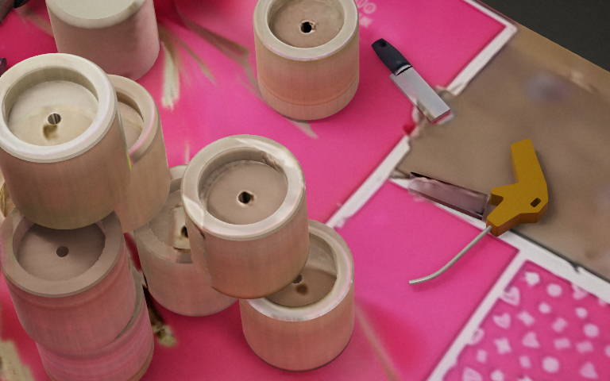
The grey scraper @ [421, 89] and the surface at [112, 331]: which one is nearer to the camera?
The surface at [112, 331].

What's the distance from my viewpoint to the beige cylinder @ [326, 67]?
6.7 ft.

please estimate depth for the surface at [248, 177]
5.9 ft.

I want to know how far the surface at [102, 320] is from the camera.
5.8 ft.

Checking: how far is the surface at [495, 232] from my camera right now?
6.6 ft.

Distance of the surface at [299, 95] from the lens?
6.8 ft.

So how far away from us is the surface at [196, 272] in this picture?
6.2 ft.

